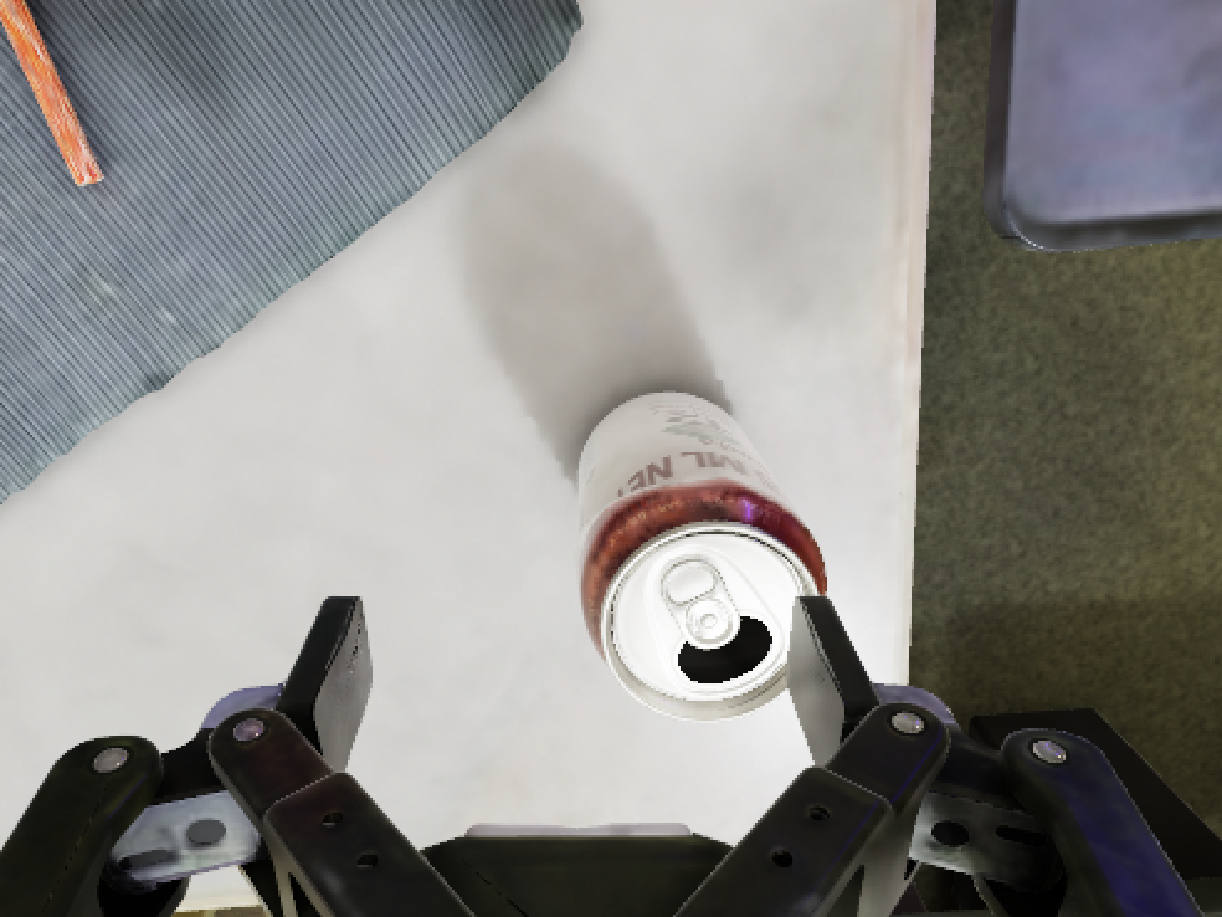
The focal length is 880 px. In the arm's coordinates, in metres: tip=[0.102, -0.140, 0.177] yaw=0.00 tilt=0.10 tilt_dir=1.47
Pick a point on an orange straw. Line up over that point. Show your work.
Orange straw: at (68, 125)
Where the gripper would land: (581, 425)
Gap right in the image: about -0.161 m
Gap up in the image: about 0.101 m
Image right, in the arm's axes = (cos(yaw), sin(yaw)) = (cos(0.00), sin(0.00)) = (1.000, 0.000)
Image up, in the arm's axes = (-sin(yaw), cos(yaw)) = (0.000, 1.000)
Move = gap right * image right + gap up * image up = -0.161 * (1.000, 0.000) + 0.101 * (0.000, 1.000) = (-0.161, 0.101) m
New position = tip + move = (0.102, -0.140) + (-0.161, 0.101) = (-0.059, -0.039) m
Distance to move = sqrt((-0.161)^2 + 0.101^2) = 0.190 m
Lined up before the move (within 0.02 m)? 0.190 >= 0.02, so no
